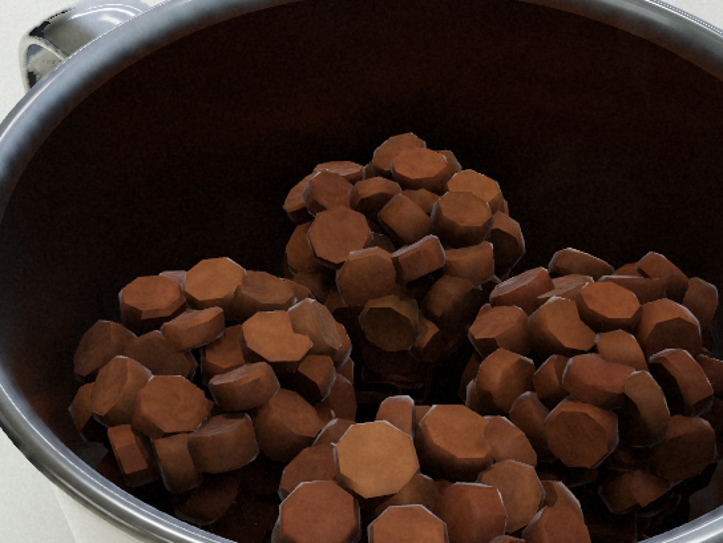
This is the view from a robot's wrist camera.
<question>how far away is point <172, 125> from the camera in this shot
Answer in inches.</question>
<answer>4.6 inches from the camera.</answer>
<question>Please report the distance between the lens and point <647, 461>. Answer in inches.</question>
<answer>4.0 inches.</answer>
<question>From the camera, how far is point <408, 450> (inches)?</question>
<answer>3.6 inches from the camera.</answer>
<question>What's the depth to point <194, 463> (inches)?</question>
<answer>Point <194, 463> sits about 3.8 inches away.</answer>
